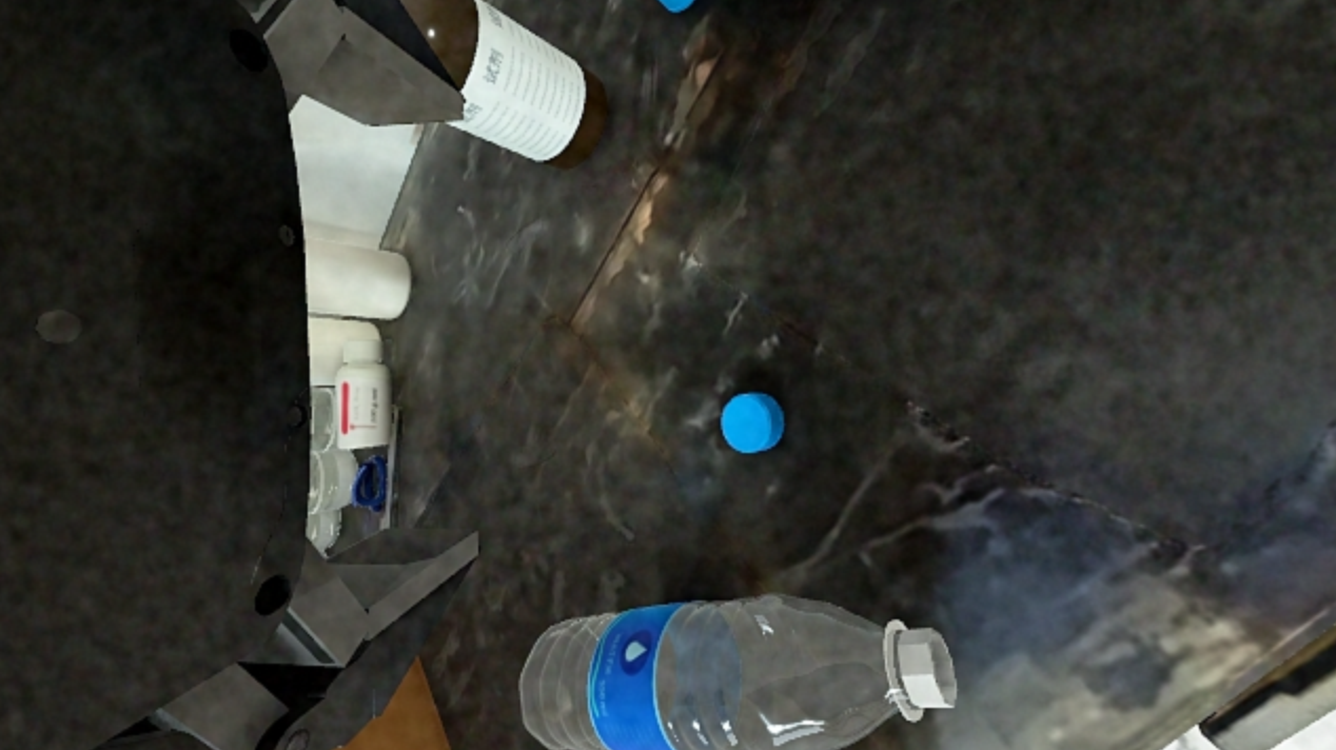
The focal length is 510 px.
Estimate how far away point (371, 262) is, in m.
0.467
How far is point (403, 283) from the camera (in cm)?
48.6
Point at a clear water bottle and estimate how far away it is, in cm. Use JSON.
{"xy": [738, 675], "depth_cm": 19.9}
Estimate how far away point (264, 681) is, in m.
0.093
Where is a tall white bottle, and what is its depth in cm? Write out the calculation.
Position in the image: (378, 287)
Edges: (352, 315), (358, 246)
Size in the image = √((358 − 352)² + (315 − 246)²) = 69 px
True size ≈ 6.4 cm
Depth = focal length × true size / size in the image = 510 × 6.4 / 69 = 47.3 cm
